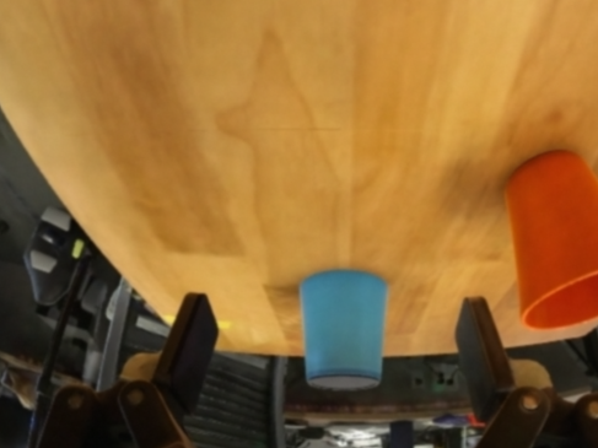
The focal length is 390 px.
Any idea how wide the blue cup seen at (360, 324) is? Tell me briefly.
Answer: 64mm, roughly.
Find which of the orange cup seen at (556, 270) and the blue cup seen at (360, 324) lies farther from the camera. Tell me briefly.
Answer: The blue cup is deeper.
